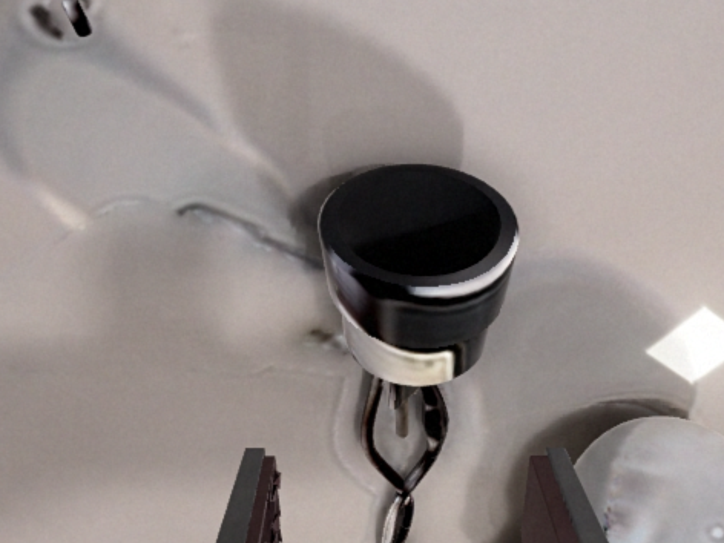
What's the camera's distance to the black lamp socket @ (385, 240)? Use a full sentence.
The camera depth at the black lamp socket @ (385, 240) is 6.8 inches.
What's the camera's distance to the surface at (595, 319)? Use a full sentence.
Judging by eye, the surface at (595, 319) is 7.9 inches from the camera.
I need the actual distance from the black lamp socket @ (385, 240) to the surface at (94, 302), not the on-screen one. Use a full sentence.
The distance of the black lamp socket @ (385, 240) from the surface at (94, 302) is about 3.3 inches.
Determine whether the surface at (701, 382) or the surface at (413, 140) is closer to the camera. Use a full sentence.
Of the surface at (413, 140) and the surface at (701, 382), the one nearer the lens is the surface at (413, 140).
